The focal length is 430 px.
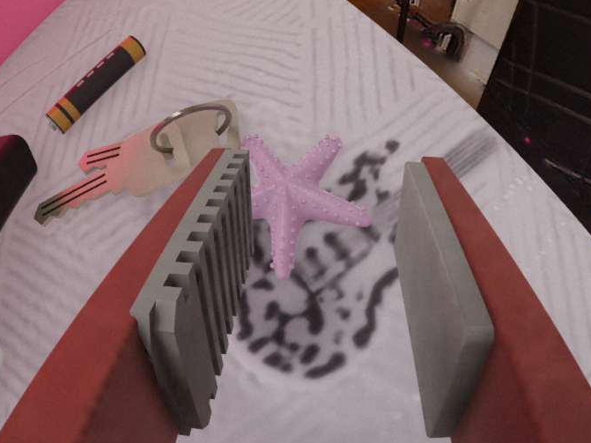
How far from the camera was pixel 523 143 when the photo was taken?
0.657 metres

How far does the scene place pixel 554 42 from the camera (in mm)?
477

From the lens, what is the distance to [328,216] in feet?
0.386

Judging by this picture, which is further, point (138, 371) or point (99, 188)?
point (99, 188)

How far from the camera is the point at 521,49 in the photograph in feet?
1.736

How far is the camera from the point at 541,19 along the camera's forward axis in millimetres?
469

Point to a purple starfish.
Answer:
(283, 209)

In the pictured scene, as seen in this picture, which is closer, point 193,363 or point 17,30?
point 193,363

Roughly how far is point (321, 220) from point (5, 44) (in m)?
0.169

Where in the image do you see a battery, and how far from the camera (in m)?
(73, 103), 0.136 m

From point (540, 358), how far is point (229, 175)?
0.154 feet

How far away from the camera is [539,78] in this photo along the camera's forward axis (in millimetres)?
539

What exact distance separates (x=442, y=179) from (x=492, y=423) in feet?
0.126

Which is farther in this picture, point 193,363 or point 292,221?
point 292,221

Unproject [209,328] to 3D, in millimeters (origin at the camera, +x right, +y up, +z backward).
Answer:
(-10, -13, -50)

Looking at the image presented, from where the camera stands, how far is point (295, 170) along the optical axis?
0.118 m

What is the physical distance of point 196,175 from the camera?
2.47 inches

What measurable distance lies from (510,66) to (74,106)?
2.030 feet

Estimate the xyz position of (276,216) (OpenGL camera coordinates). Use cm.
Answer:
(-0.5, 0.1, -11.5)
